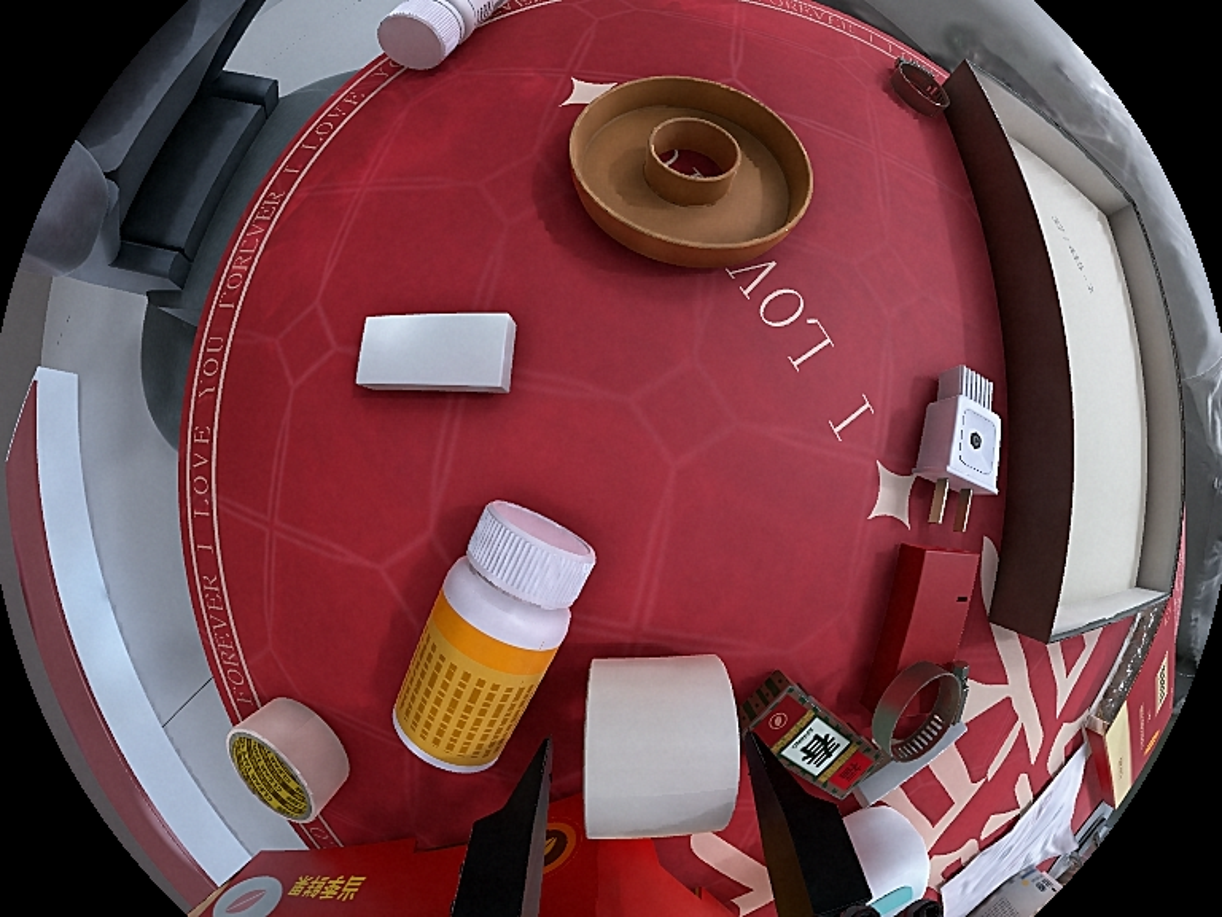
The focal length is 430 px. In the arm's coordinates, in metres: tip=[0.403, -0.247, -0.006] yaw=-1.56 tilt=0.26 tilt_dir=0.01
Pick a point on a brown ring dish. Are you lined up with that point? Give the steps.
Brown ring dish: at (700, 226)
Going straight down, the gripper lands at: (643, 699)
Gap right in the picture ≈ 0.021 m
Gap up in the picture ≈ 0.156 m
Picture right, in the arm's axes = (cos(yaw), sin(yaw)) = (cos(-1.56), sin(-1.56)) = (0.011, -1.000)
Picture up, in the arm's axes = (-sin(yaw), cos(yaw)) = (1.000, 0.011)
Move = gap right × picture right + gap up × picture up = 0.021 × (0.011, -1.000) + 0.156 × (1.000, 0.011) = (0.156, -0.019) m
New position = tip + move = (0.403, -0.247) + (0.156, -0.019) = (0.559, -0.266) m
Distance to move = √(0.156² + (-0.019)²) = 0.157 m
Lined up (within 0.02 m)? 0.157 ≥ 0.02, so no
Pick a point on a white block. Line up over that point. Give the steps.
White block: at (433, 346)
Going straight down, the gripper lands at: (643, 699)
Gap right in the picture ≈ -0.063 m
Gap up in the picture ≈ 0.111 m
Picture right, in the arm's axes = (cos(yaw), sin(yaw)) = (cos(-1.56), sin(-1.56)) = (0.011, -1.000)
Picture up, in the arm's axes = (-sin(yaw), cos(yaw)) = (1.000, 0.011)
Move = gap right × picture right + gap up × picture up = -0.063 × (0.011, -1.000) + 0.111 × (1.000, 0.011) = (0.110, 0.064) m
New position = tip + move = (0.403, -0.247) + (0.110, 0.064) = (0.513, -0.183) m
Distance to move = √(0.110² + 0.064²) = 0.127 m
Already lined up (within 0.02 m)? 0.127 ≥ 0.02, so no
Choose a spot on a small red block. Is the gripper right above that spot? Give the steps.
Small red block: at (912, 621)
Going straight down, the gripper lands at: (643, 699)
Gap right in the picture ≈ 0.091 m
Gap up in the picture ≈ 0.022 m
Picture right, in the arm's axes = (cos(yaw), sin(yaw)) = (cos(-1.56), sin(-1.56)) = (0.011, -1.000)
Picture up, in the arm's axes = (-sin(yaw), cos(yaw)) = (1.000, 0.011)
Move = gap right × picture right + gap up × picture up = 0.091 × (0.011, -1.000) + 0.022 × (1.000, 0.011) = (0.023, -0.091) m
New position = tip + move = (0.403, -0.247) + (0.023, -0.091) = (0.426, -0.338) m
Distance to move = √(0.023² + (-0.091)²) = 0.094 m
Lined up (within 0.02 m)? 0.094 ≥ 0.02, so no
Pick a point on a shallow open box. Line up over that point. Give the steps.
Shallow open box: at (1084, 401)
Going straight down, the gripper lands at: (643, 699)
Gap right in the picture ≈ 0.244 m
Gap up in the picture ≈ 0.106 m
Picture right, in the arm's axes = (cos(yaw), sin(yaw)) = (cos(-1.56), sin(-1.56)) = (0.011, -1.000)
Picture up, in the arm's axes = (-sin(yaw), cos(yaw)) = (1.000, 0.011)
Move = gap right × picture right + gap up × picture up = 0.244 × (0.011, -1.000) + 0.106 × (1.000, 0.011) = (0.109, -0.243) m
New position = tip + move = (0.403, -0.247) + (0.109, -0.243) = (0.512, -0.490) m
Distance to move = √(0.109² + (-0.243)²) = 0.266 m
Already lined up (within 0.02 m)? 0.266 ≥ 0.02, so no
